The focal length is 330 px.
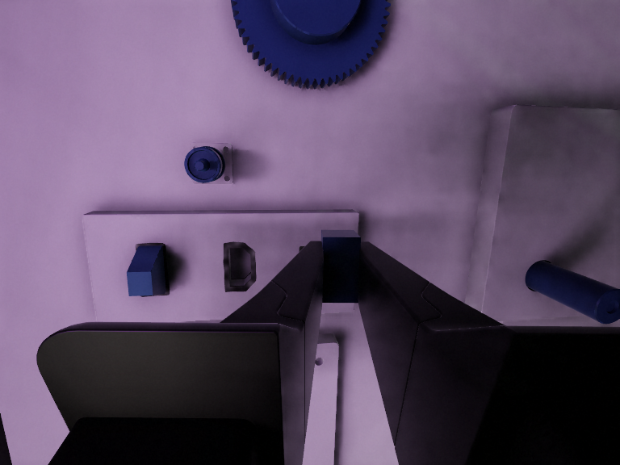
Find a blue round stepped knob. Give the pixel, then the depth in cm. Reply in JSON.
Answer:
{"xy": [202, 157], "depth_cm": 11.8}

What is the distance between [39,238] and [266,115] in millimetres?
110

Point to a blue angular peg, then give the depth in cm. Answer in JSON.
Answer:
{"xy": [143, 283], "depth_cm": 12.6}

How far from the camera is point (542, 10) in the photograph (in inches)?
5.96

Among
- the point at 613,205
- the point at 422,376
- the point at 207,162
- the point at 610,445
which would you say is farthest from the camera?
the point at 613,205

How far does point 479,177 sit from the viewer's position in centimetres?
16.6

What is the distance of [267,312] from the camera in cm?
6.3

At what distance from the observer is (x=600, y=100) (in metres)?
0.17

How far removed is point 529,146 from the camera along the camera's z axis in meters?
0.15

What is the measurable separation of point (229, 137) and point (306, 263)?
3.19 inches

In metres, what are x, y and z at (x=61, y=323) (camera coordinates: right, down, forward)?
(-0.112, 0.041, 0.150)

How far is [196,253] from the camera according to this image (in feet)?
0.47

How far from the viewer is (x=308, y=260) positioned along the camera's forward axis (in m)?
0.09

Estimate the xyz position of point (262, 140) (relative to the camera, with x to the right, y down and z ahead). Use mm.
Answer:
(-21, -40, 145)

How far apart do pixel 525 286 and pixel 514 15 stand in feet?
0.42

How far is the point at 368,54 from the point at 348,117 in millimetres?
26

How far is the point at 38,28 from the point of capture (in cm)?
12.4

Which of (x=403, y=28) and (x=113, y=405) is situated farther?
(x=403, y=28)

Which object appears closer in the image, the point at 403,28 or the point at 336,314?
the point at 403,28

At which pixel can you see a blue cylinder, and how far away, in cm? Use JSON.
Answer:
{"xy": [574, 291], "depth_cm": 14.3}
